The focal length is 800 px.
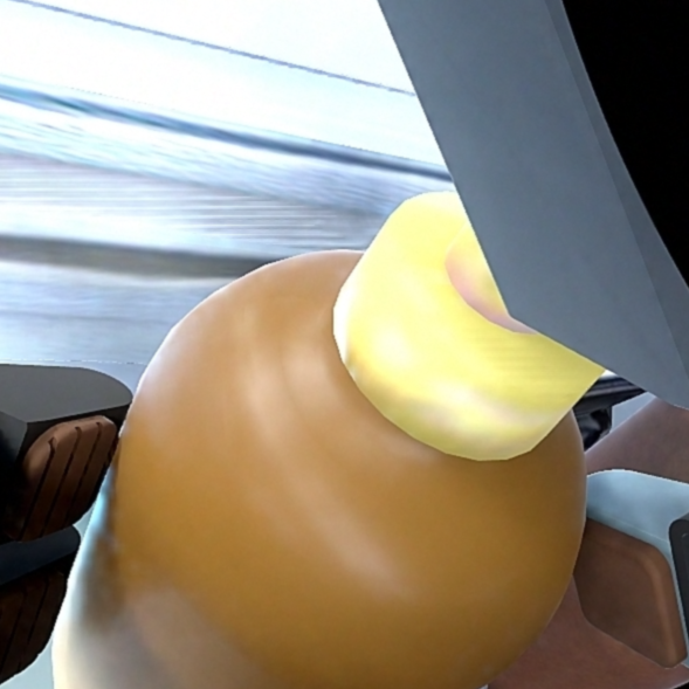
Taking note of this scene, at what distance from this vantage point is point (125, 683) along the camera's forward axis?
11.7 centimetres

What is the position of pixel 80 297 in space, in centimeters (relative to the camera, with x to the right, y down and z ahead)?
(-7.3, -1.3, 22.0)

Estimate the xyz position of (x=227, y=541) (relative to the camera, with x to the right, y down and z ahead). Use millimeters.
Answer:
(-13, 22, 89)

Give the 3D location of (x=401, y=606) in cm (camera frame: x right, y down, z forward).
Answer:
(0.6, 2.9, 8.8)

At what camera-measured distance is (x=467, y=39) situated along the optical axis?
2.3 cm

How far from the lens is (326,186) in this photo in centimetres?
21.7

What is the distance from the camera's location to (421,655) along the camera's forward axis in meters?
0.091

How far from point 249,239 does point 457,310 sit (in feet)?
0.428

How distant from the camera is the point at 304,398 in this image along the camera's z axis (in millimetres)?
91

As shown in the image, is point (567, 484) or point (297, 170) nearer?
point (567, 484)

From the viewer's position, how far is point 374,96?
0.736ft

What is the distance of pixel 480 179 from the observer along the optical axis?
0.030 m

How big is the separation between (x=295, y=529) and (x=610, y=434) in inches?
18.60

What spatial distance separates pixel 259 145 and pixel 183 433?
114 millimetres

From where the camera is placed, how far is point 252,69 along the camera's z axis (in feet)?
0.656

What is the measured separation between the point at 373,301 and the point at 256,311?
21mm

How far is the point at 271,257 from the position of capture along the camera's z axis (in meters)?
0.216

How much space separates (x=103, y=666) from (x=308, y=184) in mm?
133

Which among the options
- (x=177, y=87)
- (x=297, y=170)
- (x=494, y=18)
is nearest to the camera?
(x=494, y=18)

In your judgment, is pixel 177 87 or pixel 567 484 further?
pixel 177 87

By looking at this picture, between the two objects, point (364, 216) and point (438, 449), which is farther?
point (364, 216)

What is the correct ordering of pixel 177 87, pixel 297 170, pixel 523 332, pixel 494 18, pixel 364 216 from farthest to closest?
pixel 364 216 → pixel 297 170 → pixel 177 87 → pixel 523 332 → pixel 494 18

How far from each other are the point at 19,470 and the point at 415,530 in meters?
0.051
